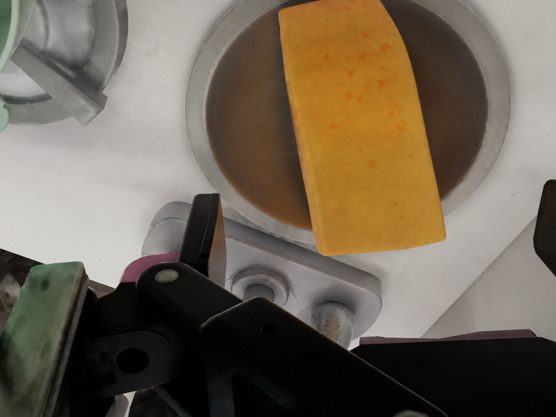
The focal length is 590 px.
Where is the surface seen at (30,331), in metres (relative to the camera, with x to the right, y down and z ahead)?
(-0.039, 0.019, 0.092)

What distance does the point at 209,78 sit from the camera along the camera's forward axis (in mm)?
295

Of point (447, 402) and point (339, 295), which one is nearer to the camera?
point (447, 402)

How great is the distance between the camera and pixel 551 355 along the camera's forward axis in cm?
9.4

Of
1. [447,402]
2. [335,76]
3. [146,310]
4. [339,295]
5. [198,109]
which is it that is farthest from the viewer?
[339,295]

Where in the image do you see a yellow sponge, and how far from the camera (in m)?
(346, 93), 0.243 m

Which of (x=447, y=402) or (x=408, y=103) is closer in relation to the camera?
(x=447, y=402)

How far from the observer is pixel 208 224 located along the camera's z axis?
13.6 centimetres

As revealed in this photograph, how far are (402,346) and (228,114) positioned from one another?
0.258 metres

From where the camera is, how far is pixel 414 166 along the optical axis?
0.256 meters

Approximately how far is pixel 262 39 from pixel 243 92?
0.033m

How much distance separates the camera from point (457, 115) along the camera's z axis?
329 millimetres

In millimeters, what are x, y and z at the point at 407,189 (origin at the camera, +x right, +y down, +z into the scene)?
(57, -8, 261)

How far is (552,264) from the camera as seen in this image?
15.2 centimetres

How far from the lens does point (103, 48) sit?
286 millimetres

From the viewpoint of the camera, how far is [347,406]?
7.6 centimetres

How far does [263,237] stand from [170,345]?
0.249 meters
